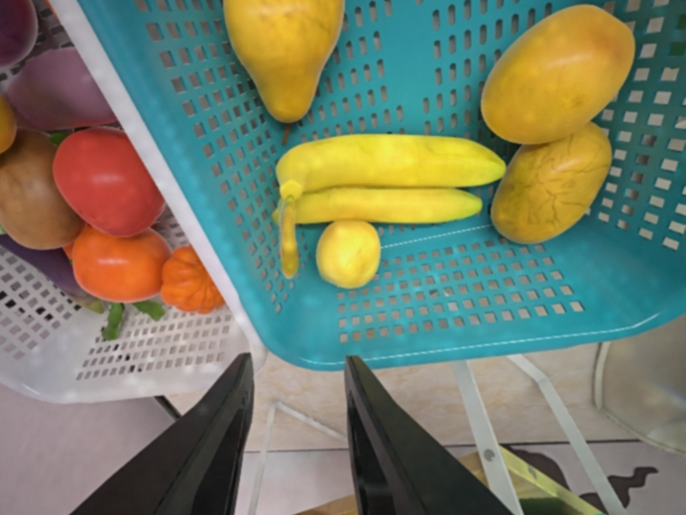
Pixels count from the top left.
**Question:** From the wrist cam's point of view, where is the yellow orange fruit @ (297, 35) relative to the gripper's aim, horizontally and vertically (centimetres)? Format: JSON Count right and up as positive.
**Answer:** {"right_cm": -0.1, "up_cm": 11.6}

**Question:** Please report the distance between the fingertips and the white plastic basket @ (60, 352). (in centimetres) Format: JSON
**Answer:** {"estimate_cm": 32.2}

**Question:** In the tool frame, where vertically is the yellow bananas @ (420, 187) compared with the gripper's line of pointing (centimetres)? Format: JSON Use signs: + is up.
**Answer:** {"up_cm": 3.1}

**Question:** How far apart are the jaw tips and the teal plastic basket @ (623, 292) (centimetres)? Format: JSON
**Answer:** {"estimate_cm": 21.9}

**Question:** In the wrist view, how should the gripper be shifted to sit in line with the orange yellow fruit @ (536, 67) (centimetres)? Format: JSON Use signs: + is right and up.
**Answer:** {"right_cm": 11.8, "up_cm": 10.2}

